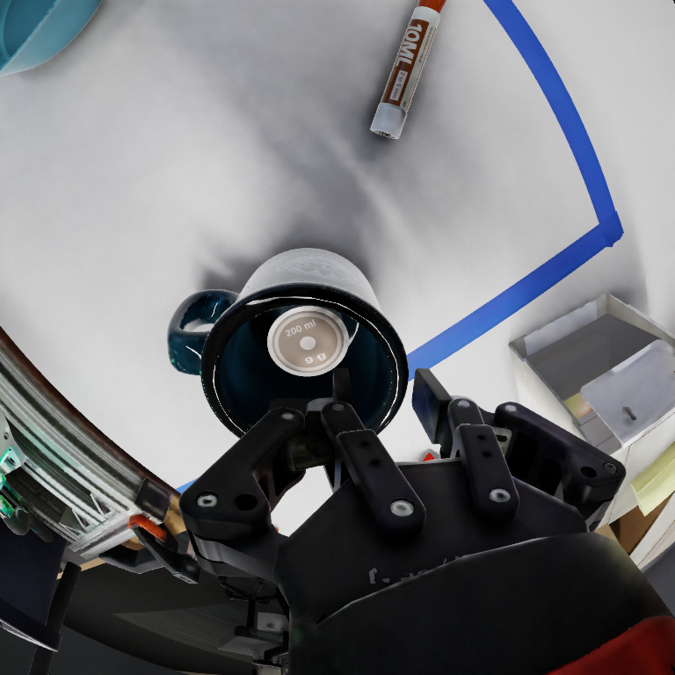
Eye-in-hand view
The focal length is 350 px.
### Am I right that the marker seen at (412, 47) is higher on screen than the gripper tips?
yes

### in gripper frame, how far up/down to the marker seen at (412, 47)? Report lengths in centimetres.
up 19.3

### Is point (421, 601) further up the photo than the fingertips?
no

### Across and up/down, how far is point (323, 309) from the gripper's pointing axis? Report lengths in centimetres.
left 2.9, up 3.3

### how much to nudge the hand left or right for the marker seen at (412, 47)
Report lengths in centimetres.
right 2.3

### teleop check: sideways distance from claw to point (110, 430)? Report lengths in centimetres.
left 25.2

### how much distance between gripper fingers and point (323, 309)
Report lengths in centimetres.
5.2

